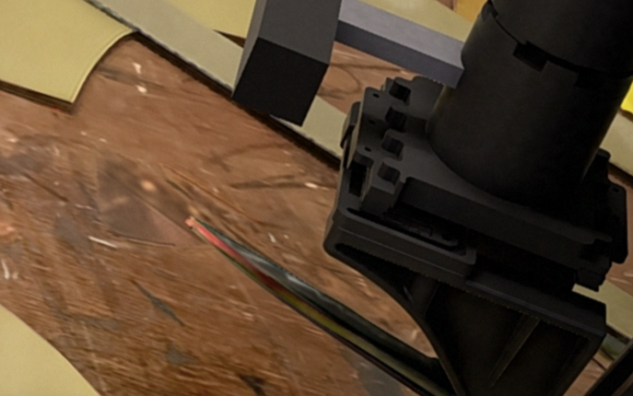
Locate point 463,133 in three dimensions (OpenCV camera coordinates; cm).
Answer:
(4.9, -2.2, 88.4)

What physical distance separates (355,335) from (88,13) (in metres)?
0.28

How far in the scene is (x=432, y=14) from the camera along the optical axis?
135.8 centimetres

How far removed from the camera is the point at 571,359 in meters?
0.91

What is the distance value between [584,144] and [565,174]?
13 mm

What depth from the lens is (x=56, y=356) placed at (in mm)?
965

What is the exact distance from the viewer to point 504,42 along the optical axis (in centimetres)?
86.6

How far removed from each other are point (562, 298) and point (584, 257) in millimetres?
18

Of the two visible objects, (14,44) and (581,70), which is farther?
(14,44)

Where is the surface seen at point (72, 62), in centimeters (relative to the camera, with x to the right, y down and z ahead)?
(-10.4, -5.8, 112.4)

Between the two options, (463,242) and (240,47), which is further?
(240,47)

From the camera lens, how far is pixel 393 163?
0.88 m

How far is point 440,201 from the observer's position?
2.882ft

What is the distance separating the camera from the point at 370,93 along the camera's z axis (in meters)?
0.93

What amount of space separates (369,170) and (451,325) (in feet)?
0.21

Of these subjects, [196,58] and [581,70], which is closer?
[581,70]

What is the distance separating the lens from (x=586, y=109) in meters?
0.87

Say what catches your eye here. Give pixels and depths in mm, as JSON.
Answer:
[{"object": "short flat strip", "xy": [136, 13], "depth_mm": 1182}]
